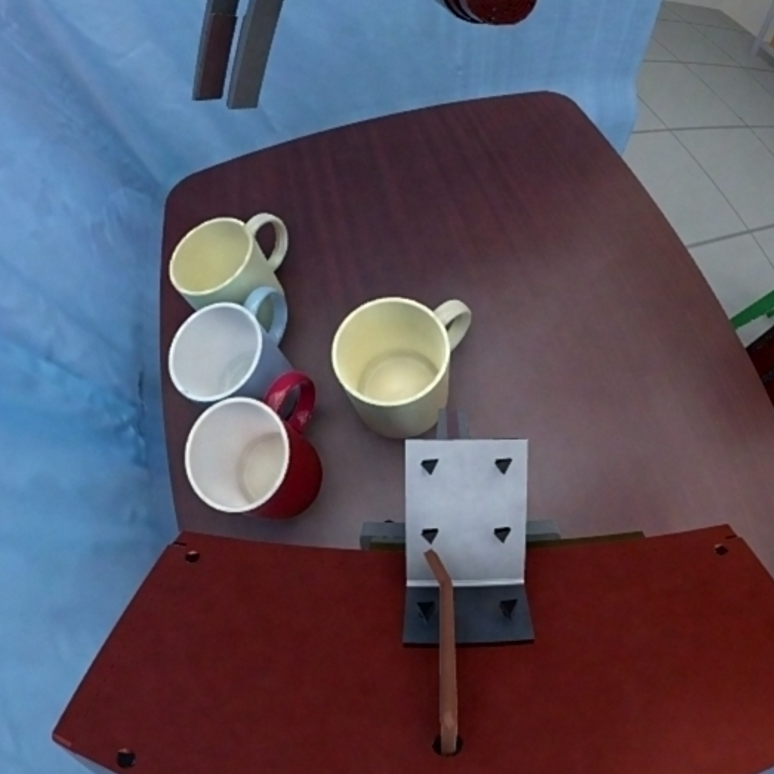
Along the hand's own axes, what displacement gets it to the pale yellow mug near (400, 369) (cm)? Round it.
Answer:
4 left, 4 down, 18 forward
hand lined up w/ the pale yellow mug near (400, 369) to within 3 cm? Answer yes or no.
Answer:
No.
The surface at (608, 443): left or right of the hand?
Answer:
right
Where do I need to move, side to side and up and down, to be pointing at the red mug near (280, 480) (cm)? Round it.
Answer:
11 left, 6 down
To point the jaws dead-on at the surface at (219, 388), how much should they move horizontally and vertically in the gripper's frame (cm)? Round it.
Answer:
21 left, 5 down
